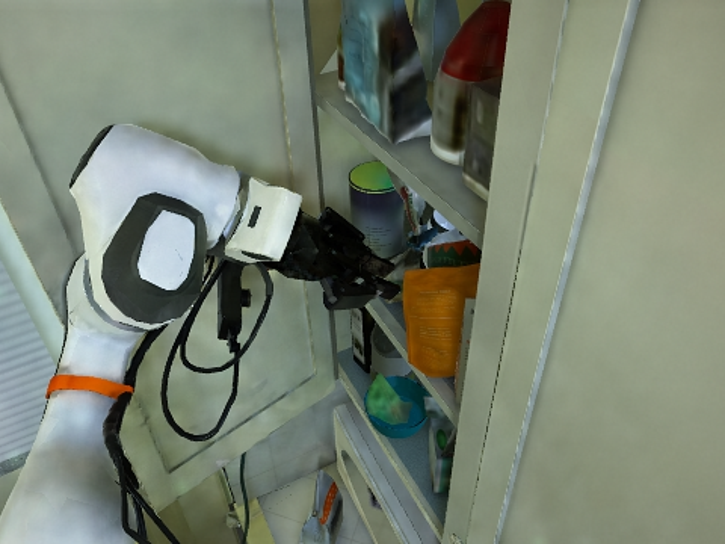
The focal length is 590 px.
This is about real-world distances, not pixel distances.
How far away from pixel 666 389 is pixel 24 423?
1051 mm

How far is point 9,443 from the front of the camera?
103.8 cm

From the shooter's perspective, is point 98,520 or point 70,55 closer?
point 98,520

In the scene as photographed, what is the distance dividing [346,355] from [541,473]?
2.211 ft

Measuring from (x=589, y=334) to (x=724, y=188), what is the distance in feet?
0.514

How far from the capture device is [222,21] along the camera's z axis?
2.132 feet

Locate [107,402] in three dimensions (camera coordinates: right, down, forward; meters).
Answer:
(-0.238, 0.122, 0.532)

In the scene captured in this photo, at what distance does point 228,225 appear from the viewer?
1.749 ft

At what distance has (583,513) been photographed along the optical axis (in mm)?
524

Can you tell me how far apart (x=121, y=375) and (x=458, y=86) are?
43.1 centimetres

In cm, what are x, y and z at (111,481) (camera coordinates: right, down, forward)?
(-20.2, 16.8, 45.8)

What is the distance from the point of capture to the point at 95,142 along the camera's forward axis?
1.547ft

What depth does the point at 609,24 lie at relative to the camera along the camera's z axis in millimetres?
331

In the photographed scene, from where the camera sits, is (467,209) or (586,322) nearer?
(586,322)

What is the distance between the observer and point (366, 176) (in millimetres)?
915

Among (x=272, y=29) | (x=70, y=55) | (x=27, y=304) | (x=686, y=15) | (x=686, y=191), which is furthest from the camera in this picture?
(x=27, y=304)

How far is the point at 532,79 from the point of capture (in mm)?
395
